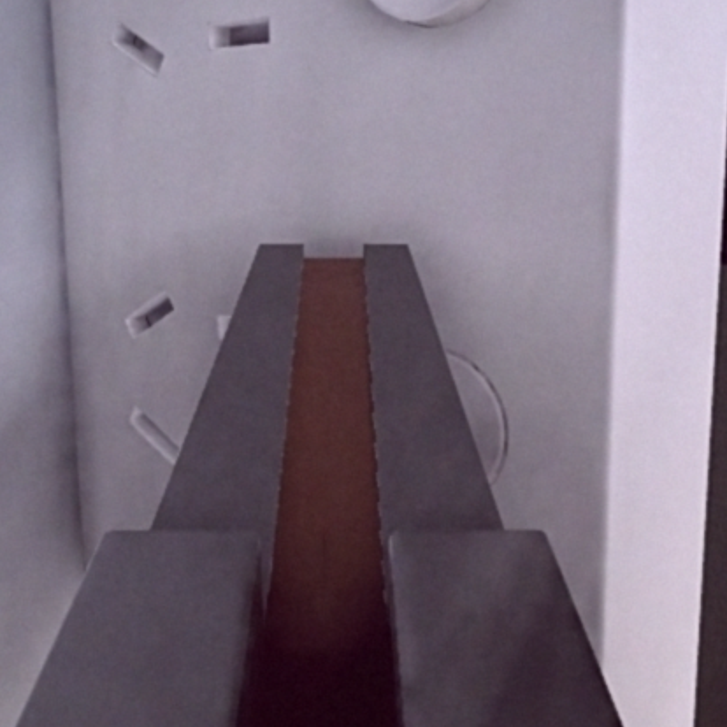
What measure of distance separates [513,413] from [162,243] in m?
0.04

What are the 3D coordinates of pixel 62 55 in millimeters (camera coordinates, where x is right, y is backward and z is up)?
(-34, -109, 34)

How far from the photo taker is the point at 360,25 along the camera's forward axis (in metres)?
0.09

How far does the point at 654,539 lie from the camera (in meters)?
0.09

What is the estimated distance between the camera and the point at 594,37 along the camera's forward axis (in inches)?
2.95

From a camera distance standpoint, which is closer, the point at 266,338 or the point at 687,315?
the point at 266,338

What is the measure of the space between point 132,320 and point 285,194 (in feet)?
0.09

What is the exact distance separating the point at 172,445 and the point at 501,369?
0.04 m

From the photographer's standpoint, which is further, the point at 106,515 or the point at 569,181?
the point at 106,515

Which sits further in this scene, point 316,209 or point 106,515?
point 106,515

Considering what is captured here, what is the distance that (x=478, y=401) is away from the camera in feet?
0.28

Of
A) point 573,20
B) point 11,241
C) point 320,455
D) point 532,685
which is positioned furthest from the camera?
point 11,241

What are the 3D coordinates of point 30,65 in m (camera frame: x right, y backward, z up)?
(-0.037, -0.109, 0.033)

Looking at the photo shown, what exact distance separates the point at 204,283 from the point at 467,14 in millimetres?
39

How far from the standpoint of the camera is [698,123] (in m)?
0.09

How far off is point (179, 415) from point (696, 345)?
5.4 cm

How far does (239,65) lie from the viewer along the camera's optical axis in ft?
0.31

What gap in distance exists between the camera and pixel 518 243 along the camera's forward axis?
0.268ft

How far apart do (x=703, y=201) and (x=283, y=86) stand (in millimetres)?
41

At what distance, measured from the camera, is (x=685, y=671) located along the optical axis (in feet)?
0.35

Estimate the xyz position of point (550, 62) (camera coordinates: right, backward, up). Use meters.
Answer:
(0.015, -0.077, 0.024)

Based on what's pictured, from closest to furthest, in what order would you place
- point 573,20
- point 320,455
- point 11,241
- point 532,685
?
point 532,685 → point 320,455 → point 573,20 → point 11,241

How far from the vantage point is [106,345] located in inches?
4.45
